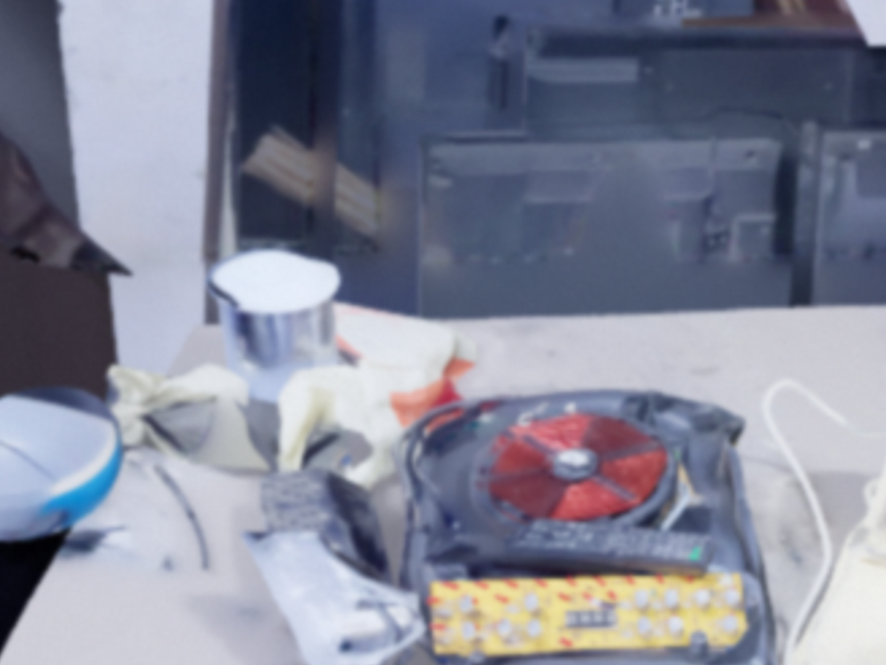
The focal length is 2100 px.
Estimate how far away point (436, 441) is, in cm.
214.7
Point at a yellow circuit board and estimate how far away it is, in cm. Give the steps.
Position in the image: (679, 601)
Edge pixels: (432, 618), (742, 608)
Span in the image = √((742 - 432)² + (618 - 608)²) = 310 px
Actual span ≈ 27.5 cm
Depth = focal length · actual span / span in the image = 2100 · 27.5 / 310 = 186.3 cm
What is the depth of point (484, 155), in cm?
316.4
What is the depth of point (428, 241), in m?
3.23
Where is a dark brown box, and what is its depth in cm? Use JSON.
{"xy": [55, 279], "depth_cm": 331.8}
